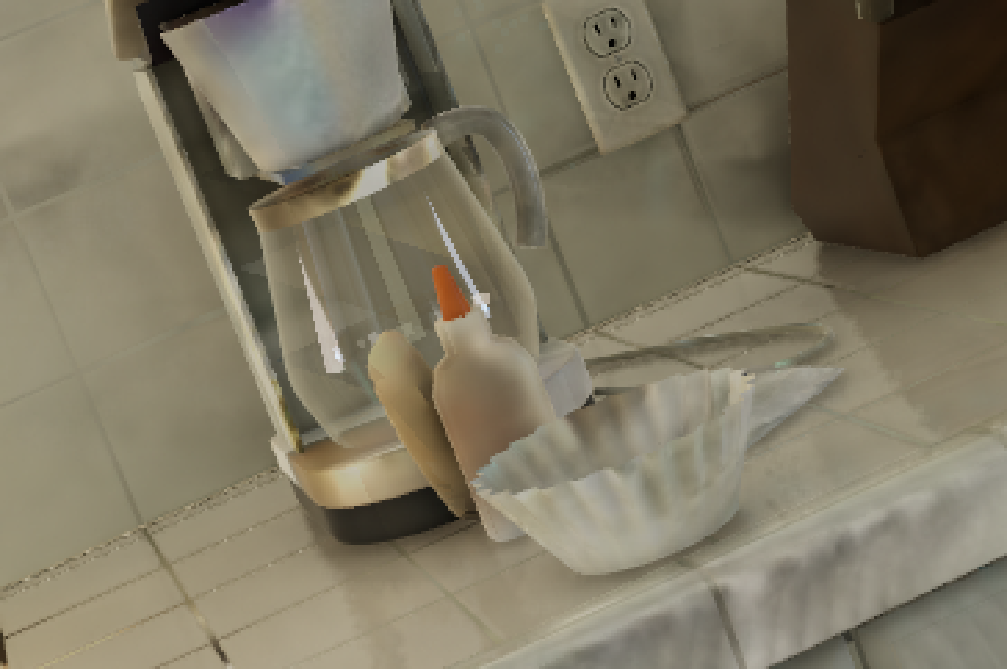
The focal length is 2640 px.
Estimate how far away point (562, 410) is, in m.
1.460
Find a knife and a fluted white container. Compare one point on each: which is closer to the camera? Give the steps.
Knife: at (878, 6), depth: about 152.4 cm
Fluted white container: at (684, 454), depth: about 120.1 cm
Compare the depths: 120.1 < 152.4
Answer: fluted white container
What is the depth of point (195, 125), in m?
1.565
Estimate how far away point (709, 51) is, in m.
1.814
